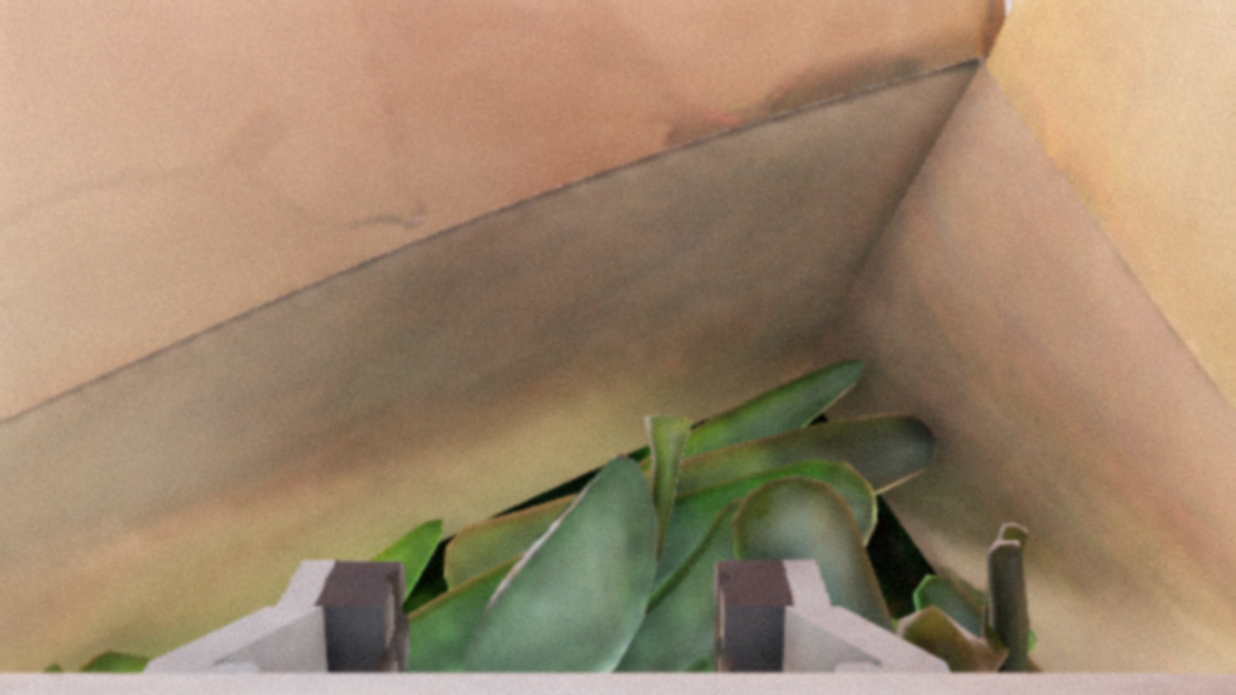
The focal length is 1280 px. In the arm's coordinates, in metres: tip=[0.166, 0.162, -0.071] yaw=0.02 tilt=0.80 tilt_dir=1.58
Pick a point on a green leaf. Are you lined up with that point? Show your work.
Green leaf: at (582, 587)
Where the gripper would land, going straight down: (562, 612)
Offset right in the picture ~ 0.003 m
Offset up in the picture ~ 0.004 m
Picture right, in the arm's axes = (cos(yaw), sin(yaw)) = (cos(0.02), sin(0.02)) = (1.000, 0.020)
Picture up, in the arm's axes = (-sin(yaw), cos(yaw)) = (-0.020, 1.000)
Move = offset right * picture right + offset up * picture up = 0.003 * (1.000, 0.020) + 0.004 * (-0.020, 1.000) = (0.003, 0.004) m
Target = tip + move = (0.166, 0.162) + (0.003, 0.004) = (0.169, 0.166) m
Length of the move = sqrt(0.003**2 + 0.004**2) = 0.005 m
Lined up (within 0.02 m)? 0.005 < 0.02, so yes
